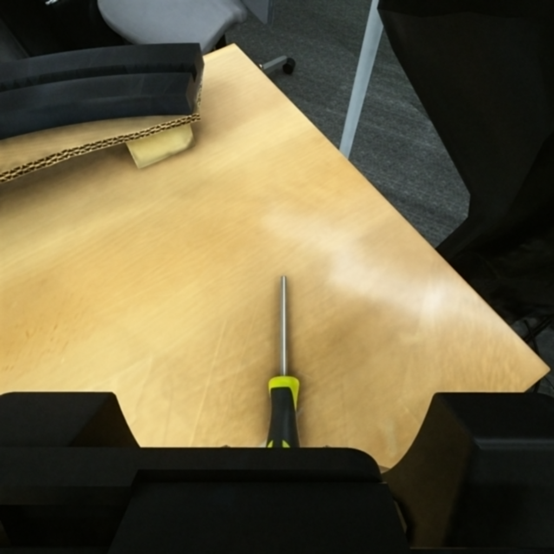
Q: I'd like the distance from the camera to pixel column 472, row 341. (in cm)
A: 22.6 centimetres
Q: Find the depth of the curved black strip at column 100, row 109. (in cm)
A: 24.7 centimetres
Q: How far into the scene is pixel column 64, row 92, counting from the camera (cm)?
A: 24.2 centimetres
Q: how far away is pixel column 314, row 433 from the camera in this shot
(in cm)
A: 20.5 centimetres
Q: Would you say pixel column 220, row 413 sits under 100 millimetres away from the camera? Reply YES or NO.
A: NO
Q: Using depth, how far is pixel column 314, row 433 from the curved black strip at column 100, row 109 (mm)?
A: 294 millimetres
